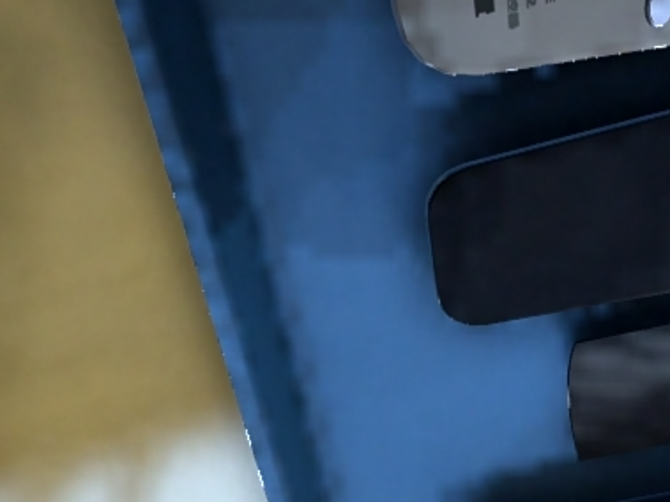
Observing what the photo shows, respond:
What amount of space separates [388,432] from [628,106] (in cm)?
9.5

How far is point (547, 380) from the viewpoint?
0.166 metres

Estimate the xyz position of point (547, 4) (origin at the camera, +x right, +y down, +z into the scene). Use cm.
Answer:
(3.5, -4.0, 11.2)

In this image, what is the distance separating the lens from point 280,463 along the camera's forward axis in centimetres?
14.9

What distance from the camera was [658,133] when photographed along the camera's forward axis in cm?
12.9

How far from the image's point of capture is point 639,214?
0.441 ft

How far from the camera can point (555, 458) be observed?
17.6 centimetres

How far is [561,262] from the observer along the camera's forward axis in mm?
136

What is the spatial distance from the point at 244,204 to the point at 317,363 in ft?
0.150

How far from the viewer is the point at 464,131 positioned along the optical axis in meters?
0.141

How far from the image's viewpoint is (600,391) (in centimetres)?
16.8

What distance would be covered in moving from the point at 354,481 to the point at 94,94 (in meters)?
0.119

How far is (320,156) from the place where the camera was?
0.139 meters

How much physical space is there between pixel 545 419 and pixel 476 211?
72 millimetres

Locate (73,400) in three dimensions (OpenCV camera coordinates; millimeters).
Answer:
(-69, 39, 156)

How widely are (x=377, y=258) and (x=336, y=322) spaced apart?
19mm

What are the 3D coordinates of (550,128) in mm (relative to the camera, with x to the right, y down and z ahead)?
(45, -26, 143)
